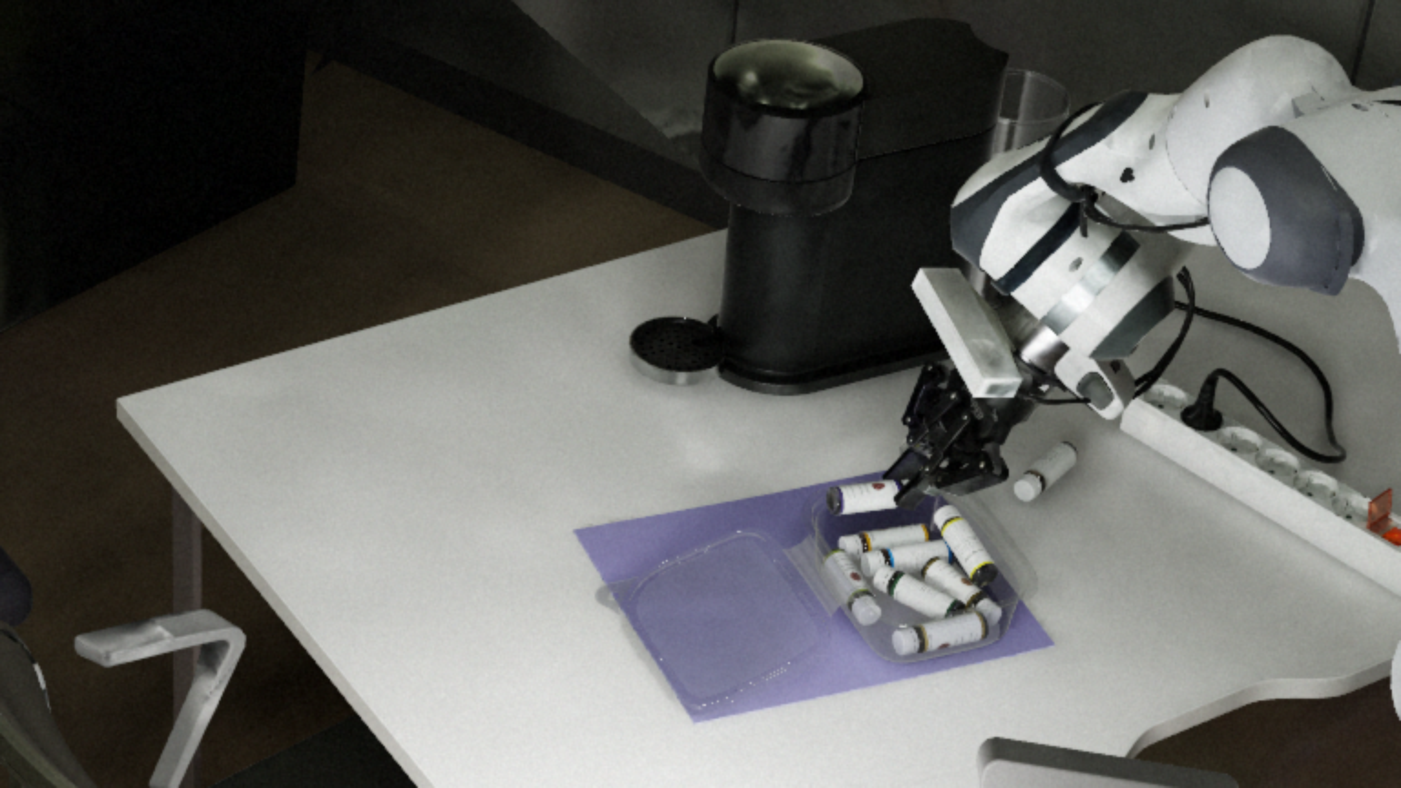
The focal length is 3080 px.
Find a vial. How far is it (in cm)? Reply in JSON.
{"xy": [883, 493], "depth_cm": 255.5}
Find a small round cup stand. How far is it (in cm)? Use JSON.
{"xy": [664, 360], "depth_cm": 276.7}
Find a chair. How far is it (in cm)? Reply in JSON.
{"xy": [212, 637], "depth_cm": 249.4}
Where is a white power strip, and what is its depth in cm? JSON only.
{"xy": [1243, 467], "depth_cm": 271.0}
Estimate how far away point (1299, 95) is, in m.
2.036
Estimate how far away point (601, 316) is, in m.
2.874
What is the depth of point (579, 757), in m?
2.372
